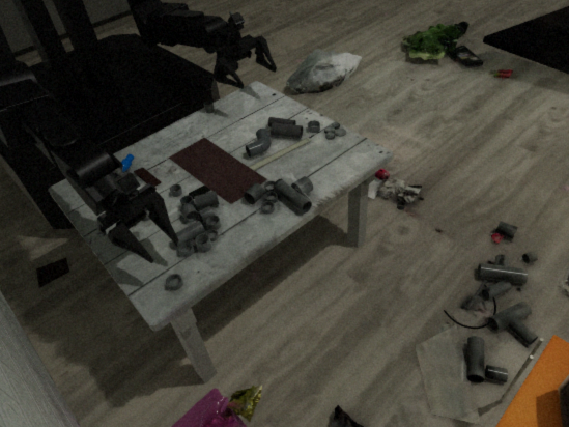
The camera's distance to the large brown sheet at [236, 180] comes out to 926 mm.
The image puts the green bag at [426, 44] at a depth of 1727 mm.
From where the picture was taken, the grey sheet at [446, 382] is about 880 mm away.
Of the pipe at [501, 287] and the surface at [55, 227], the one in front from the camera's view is the pipe at [501, 287].
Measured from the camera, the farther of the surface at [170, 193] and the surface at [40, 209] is the surface at [40, 209].
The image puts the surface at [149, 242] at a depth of 829 mm.
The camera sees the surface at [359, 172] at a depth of 914 mm.
